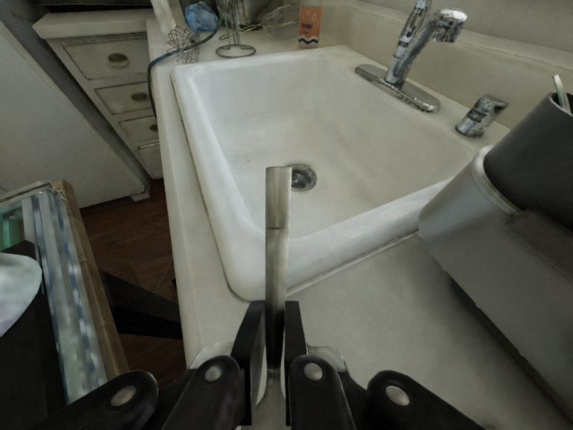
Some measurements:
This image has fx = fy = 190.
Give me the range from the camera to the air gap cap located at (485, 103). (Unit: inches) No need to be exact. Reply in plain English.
The camera is 12 inches from the air gap cap located at (485, 103).

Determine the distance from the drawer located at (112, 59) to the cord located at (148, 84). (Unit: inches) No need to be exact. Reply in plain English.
I get 26 inches.

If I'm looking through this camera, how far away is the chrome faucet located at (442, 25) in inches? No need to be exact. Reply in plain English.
About 8 inches from the camera.

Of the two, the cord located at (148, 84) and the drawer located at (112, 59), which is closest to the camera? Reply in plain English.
It looks like the cord is nearer.

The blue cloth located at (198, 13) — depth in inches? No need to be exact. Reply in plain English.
Roughly 27 inches from the viewpoint.

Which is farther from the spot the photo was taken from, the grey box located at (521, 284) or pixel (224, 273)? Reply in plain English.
The more distant is pixel (224, 273).

